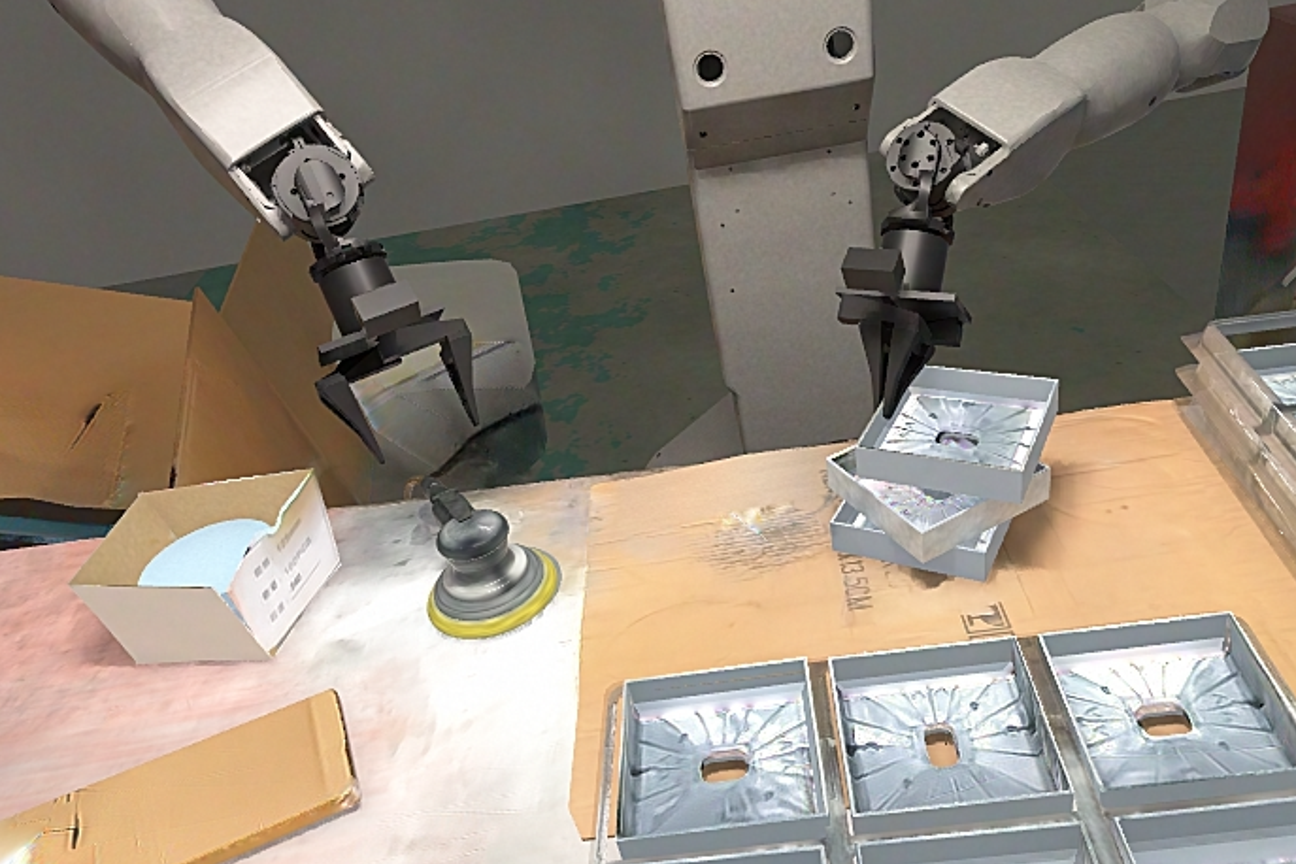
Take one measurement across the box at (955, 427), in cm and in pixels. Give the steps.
True size ≈ 13.7 cm
Edge pixels: (873, 415), (1045, 442)
Size in the image = sqrt((1045 - 873)^2 + (442 - 415)^2) = 174 px
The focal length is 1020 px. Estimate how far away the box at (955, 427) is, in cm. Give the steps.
Depth = focal length * true size / size in the image = 1020 * 13.7 / 174 = 80.3 cm
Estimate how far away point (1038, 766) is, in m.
0.65
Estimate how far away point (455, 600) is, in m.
0.86
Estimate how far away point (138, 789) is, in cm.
74.2
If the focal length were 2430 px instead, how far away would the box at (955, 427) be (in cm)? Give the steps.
Depth = focal length * true size / size in the image = 2430 * 13.7 / 174 = 191.3 cm
